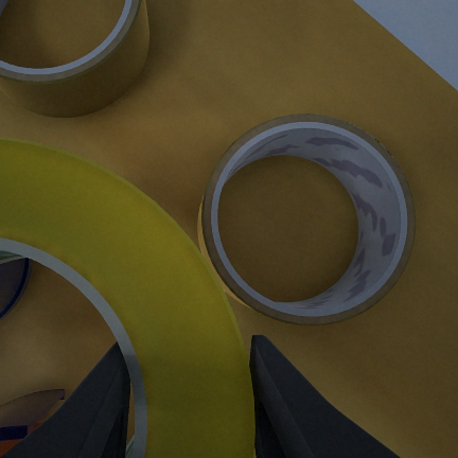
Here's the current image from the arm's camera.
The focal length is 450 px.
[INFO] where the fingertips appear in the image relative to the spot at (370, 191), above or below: below
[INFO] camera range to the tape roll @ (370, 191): 21.2 cm
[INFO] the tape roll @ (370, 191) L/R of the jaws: right
